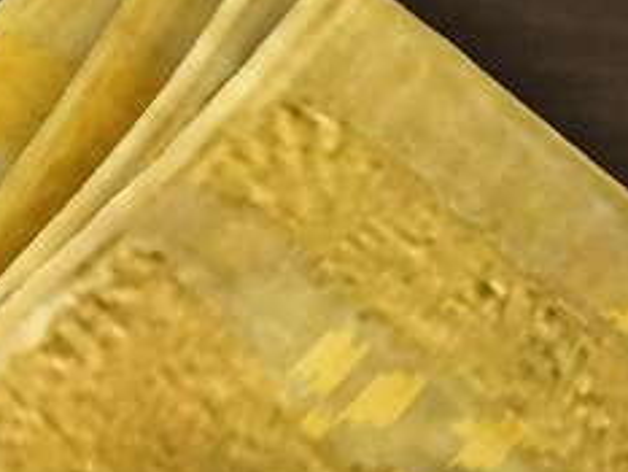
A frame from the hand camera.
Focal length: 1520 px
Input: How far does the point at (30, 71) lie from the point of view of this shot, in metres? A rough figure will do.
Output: 0.20 metres.
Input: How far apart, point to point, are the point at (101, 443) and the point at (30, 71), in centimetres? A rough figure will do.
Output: 5 centimetres.
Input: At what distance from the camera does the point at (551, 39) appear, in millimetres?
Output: 209 millimetres.
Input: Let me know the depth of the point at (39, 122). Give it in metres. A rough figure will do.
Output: 0.20 metres.
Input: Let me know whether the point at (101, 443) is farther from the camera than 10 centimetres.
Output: Yes.
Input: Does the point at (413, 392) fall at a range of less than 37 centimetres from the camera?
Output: Yes.
